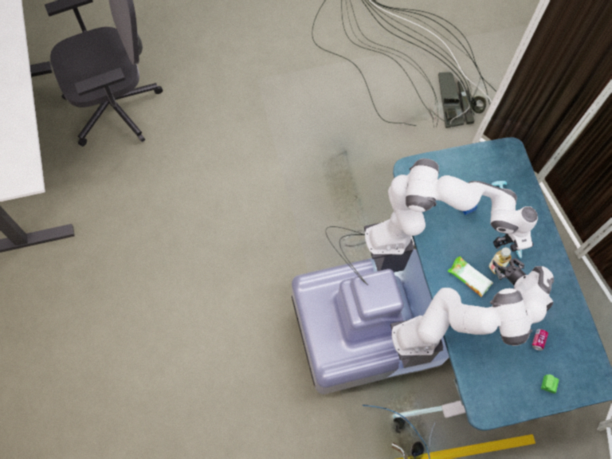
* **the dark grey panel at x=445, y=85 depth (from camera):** 4.60 meters.
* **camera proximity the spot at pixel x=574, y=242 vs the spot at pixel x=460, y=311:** The spot at pixel x=460, y=311.
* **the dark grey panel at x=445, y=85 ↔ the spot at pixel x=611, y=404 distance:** 2.19 meters.
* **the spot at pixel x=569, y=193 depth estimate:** 4.03 meters.
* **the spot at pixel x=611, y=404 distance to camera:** 3.77 meters.
